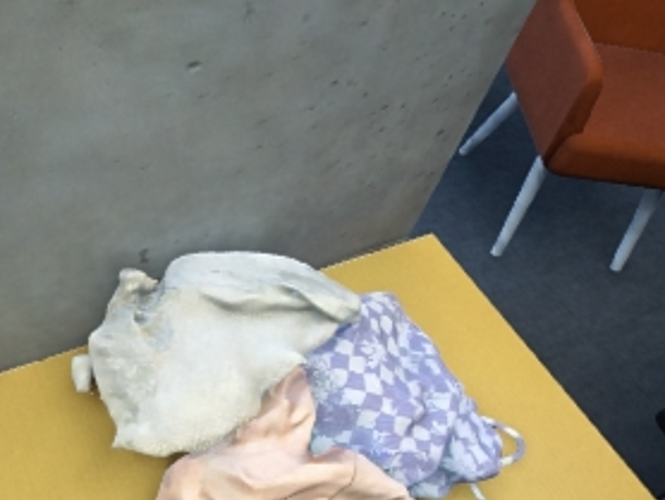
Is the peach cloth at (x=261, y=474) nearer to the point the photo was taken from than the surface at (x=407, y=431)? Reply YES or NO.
YES
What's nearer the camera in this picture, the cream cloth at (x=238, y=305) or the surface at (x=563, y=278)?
the cream cloth at (x=238, y=305)
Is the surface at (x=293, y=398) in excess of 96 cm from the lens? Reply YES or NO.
NO
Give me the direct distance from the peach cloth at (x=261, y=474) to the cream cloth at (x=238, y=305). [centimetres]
13.1 cm
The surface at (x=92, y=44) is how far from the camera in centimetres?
33.1 cm
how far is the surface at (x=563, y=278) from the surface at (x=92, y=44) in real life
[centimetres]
172.9 cm
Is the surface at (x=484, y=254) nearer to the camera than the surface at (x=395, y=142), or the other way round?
the surface at (x=395, y=142)
